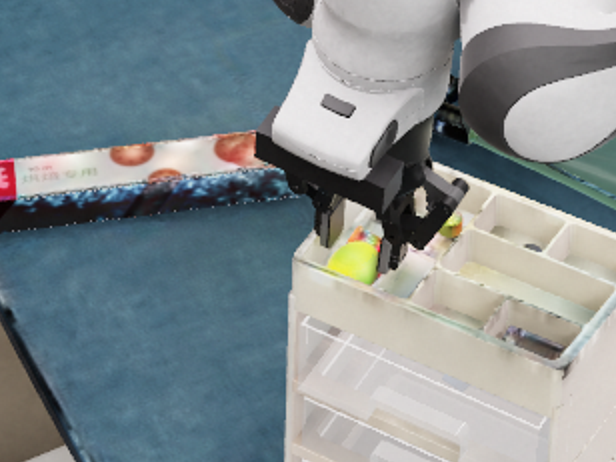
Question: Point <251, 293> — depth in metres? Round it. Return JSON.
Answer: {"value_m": 2.2}

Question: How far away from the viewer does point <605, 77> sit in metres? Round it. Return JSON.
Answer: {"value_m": 1.6}

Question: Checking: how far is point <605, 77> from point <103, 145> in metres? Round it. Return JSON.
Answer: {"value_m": 0.8}

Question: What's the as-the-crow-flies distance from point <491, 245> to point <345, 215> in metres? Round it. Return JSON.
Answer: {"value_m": 0.1}

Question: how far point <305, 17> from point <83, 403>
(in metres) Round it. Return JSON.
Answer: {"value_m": 0.3}

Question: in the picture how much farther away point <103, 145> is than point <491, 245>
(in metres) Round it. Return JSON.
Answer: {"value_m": 0.4}

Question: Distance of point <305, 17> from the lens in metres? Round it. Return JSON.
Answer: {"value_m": 2.0}

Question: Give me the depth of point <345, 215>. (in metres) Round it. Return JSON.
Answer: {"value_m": 1.9}

